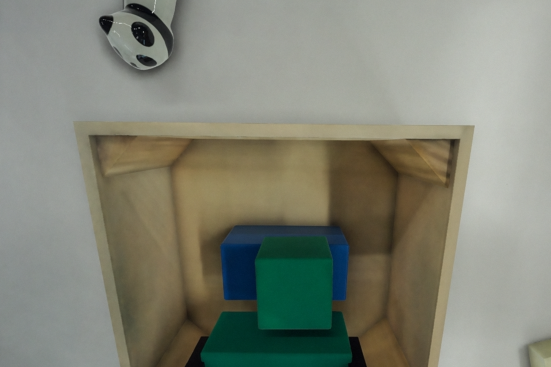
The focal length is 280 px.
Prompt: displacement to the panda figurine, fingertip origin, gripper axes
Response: 6.0 centimetres to the left, 14.8 centimetres up, 2.7 centimetres forward

